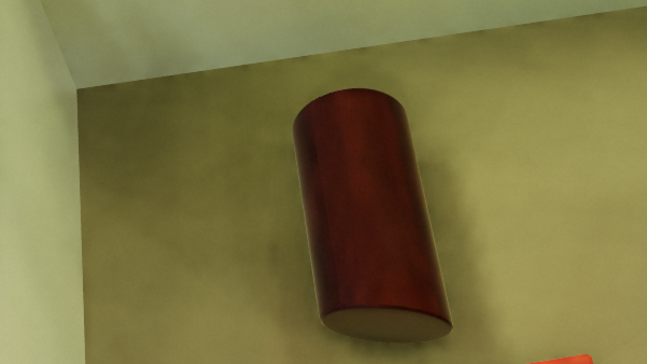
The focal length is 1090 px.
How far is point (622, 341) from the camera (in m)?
0.247
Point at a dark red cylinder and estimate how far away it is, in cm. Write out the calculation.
Location: (346, 166)
Opposite edges: (336, 90), (391, 343)
Span in pixels = √((391 − 336)² + (343 − 90)²) = 259 px
Actual span ≈ 5.9 cm
Distance from the camera = focal length × actual span / span in pixels = 1090 × 5.9 / 259 = 24.8 cm
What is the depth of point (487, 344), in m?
0.248
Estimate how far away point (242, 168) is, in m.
0.274
